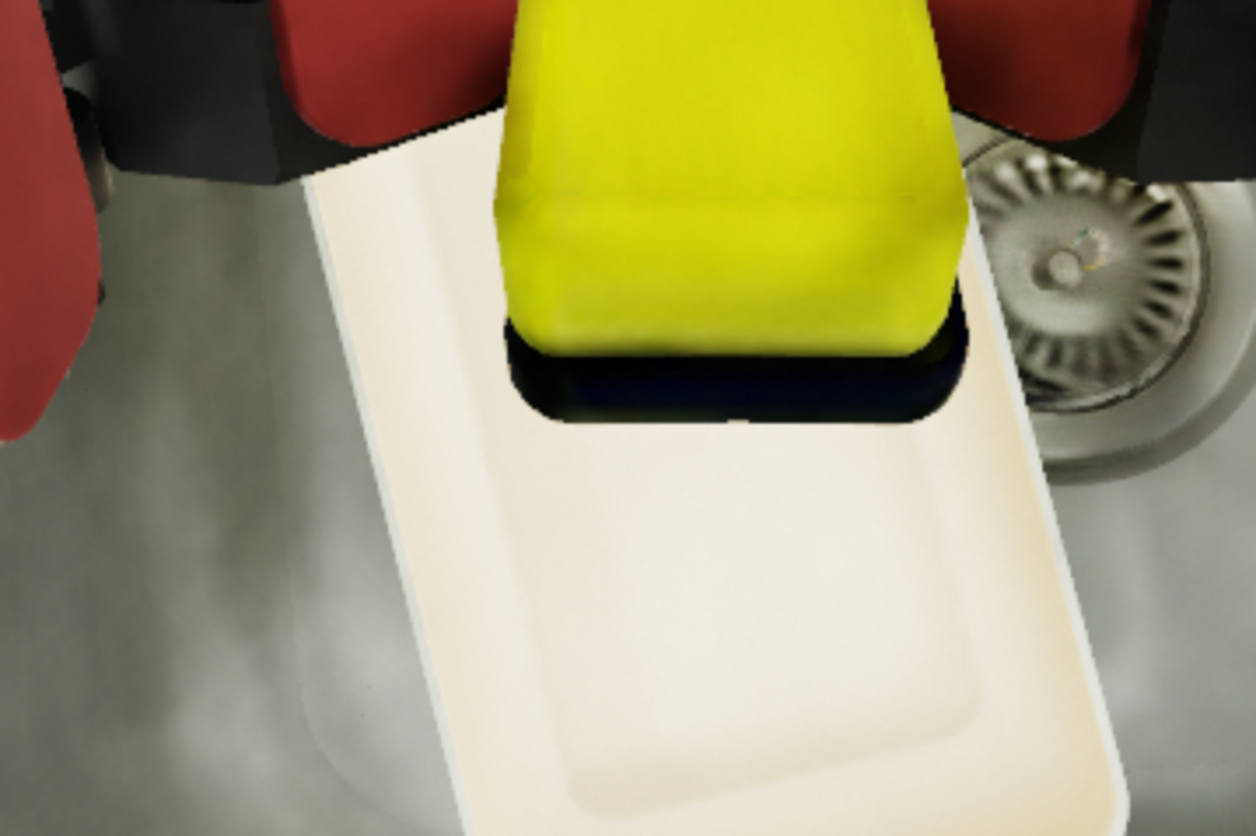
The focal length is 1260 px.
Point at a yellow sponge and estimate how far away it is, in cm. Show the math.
Position in the image: (802, 103)
Edges: (514, 50), (937, 50)
Size in pixels = 937 - 514 = 423 px
Actual size ≈ 4.0 cm
Depth = focal length * actual size / size in pixels = 1260 * 4.0 / 423 = 11.9 cm
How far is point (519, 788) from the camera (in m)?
0.284
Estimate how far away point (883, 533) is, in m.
0.334
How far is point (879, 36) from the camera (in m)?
0.121
